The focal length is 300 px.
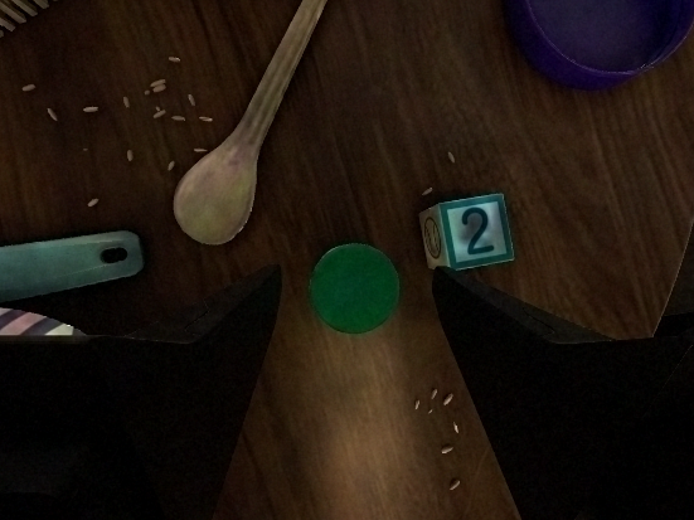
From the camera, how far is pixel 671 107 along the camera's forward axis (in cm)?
16.3

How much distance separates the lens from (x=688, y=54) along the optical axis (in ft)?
0.535

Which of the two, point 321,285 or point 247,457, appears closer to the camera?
point 321,285

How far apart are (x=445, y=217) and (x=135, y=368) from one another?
0.381 ft

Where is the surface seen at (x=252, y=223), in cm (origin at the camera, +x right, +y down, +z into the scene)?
(-4.8, -1.9, 15.3)

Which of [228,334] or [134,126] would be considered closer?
[228,334]

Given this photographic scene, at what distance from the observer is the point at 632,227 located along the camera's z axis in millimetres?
163

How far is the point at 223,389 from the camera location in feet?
0.219

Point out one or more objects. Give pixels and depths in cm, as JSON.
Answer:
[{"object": "wooden spoon", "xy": [200, 214], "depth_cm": 15.0}, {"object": "green cylinder block", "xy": [359, 305], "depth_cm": 9.6}, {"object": "toy alphabet block", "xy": [461, 237], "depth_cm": 12.7}]

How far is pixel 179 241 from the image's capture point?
15.2cm

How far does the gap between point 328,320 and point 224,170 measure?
101 millimetres

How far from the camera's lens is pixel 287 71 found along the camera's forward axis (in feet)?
0.483

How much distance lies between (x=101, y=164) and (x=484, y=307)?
183 mm

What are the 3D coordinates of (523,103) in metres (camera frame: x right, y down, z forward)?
(0.096, -0.085, 0.159)

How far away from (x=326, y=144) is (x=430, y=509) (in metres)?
0.200

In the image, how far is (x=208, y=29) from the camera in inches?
5.92

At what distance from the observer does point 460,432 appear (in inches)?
6.32

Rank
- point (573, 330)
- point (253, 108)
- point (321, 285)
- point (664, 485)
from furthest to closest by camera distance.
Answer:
point (253, 108) → point (321, 285) → point (573, 330) → point (664, 485)
